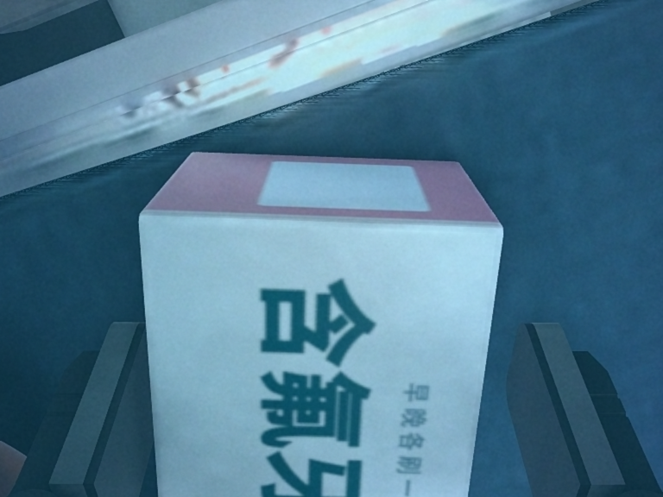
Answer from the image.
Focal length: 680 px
Which is farther away in this picture, point (53, 443) or point (121, 211)? Reply in plain English. Answer: Looks like point (121, 211).
How far into the scene is point (636, 255), counting from the camera? Reply in plain English. Answer: The depth is 155 millimetres.
Compute the depth of point (589, 72) in camera coordinates. Reply in plain English. Answer: The depth is 140 millimetres.
How far is point (60, 28) from me, looking through this camera? Reply in plain English. Answer: 533 millimetres or so.
For point (253, 135) and point (630, 451), how much farther from the camera is the first? Reply in plain English. Answer: Around 39 millimetres deeper.
Judging from the image, how far is point (53, 443) from point (636, 255)? Reply in plain English. Answer: About 126 millimetres.
